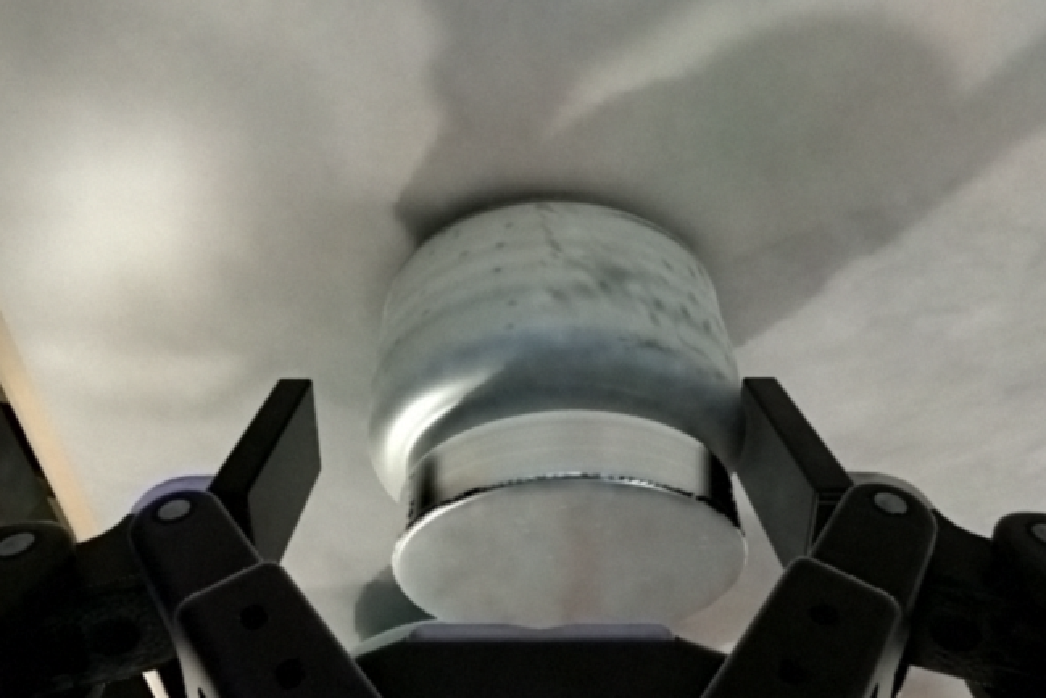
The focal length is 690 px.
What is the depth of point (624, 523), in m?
0.11
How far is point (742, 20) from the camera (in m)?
0.12
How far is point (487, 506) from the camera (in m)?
0.11
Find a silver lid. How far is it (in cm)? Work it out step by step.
Pixel: (664, 550)
Edge pixels: (396, 521), (739, 516)
Size in the image = √((739 - 396)² + (521 - 516)²) = 343 px
Actual size ≈ 5.7 cm
Distance = focal length · actual size / size in the image = 690 · 5.7 / 343 = 11.5 cm
